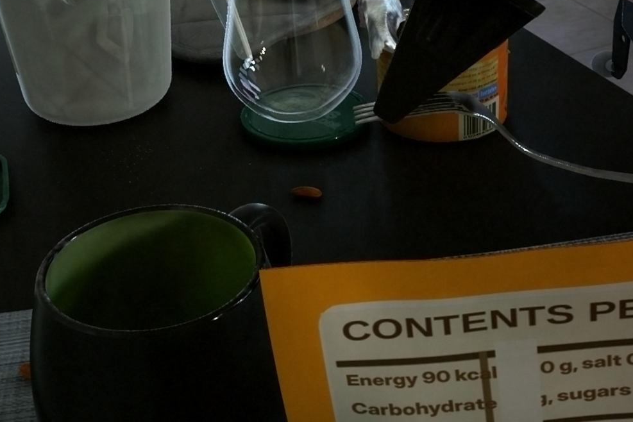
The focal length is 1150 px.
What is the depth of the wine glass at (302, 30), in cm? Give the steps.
Real size: about 8.4 cm
Edge pixels: (225, 30), (357, 30)
Size in pixels = 357 - 225 = 132 px
Distance = focal length * real size / size in pixels = 1150 * 8.4 / 132 = 73.2 cm
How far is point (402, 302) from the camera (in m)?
0.286
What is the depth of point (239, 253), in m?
0.468
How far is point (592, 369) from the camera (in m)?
0.293
